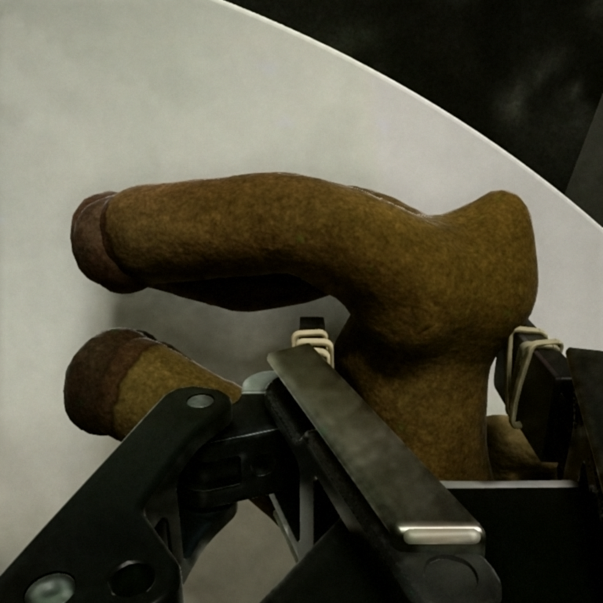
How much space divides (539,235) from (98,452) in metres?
0.184

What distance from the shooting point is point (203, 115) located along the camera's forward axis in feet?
0.638

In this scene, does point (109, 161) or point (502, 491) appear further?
point (109, 161)

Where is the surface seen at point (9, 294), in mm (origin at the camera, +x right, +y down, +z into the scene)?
(-104, -3, 215)

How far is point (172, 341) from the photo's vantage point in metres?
0.221

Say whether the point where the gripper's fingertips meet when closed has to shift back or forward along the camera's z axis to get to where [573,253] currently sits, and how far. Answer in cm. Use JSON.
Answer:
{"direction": "forward", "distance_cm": 3.8}

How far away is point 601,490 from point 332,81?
147mm

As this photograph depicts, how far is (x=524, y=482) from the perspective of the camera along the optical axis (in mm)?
99

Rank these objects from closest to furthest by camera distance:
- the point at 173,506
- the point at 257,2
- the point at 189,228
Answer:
the point at 173,506
the point at 189,228
the point at 257,2

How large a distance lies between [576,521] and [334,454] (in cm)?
3.7

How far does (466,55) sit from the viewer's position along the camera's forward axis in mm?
1195

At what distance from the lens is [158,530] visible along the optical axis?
10.1 centimetres

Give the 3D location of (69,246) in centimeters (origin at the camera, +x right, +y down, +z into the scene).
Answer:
(-8.1, -1.9, 21.0)

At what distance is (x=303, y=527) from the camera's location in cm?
10.7

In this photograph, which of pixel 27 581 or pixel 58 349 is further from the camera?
pixel 58 349

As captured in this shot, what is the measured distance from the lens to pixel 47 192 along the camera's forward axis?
20.3 cm

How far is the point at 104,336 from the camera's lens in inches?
6.49

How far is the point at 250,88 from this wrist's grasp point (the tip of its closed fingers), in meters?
0.095

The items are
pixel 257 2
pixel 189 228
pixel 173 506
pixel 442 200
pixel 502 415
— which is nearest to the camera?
pixel 173 506

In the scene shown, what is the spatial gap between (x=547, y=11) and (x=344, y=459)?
131.5 centimetres

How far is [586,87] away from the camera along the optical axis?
3.987 feet

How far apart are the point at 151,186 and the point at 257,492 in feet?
0.278

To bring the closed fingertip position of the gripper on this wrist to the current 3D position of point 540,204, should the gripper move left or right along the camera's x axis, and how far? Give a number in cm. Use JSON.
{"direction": "right", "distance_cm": 5.1}

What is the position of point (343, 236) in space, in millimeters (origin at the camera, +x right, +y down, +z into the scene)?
(10, -15, 141)

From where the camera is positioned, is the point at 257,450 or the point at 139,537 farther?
the point at 257,450

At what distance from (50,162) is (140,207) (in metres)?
0.065

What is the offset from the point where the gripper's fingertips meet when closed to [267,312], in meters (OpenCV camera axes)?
(-0.042, -0.008, 0.046)
